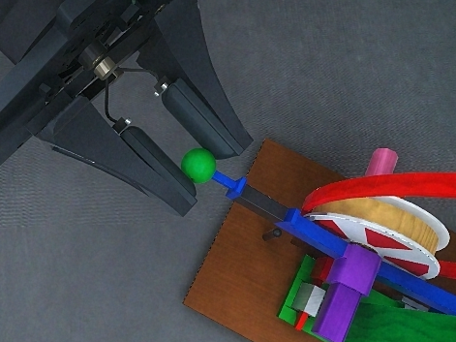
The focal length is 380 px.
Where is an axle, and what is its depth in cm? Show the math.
Pixel: (340, 295)
Edge pixels: (326, 339), (348, 286)
Size in the image = √((348 − 326)² + (339 − 286)²) = 57 px
True size ≈ 2.9 cm
Depth = focal length × true size / size in the image = 380 × 2.9 / 57 = 19.3 cm
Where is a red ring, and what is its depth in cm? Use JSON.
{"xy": [437, 187], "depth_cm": 12.9}
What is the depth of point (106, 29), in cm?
18.1
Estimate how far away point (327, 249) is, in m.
0.199
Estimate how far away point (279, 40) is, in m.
0.307
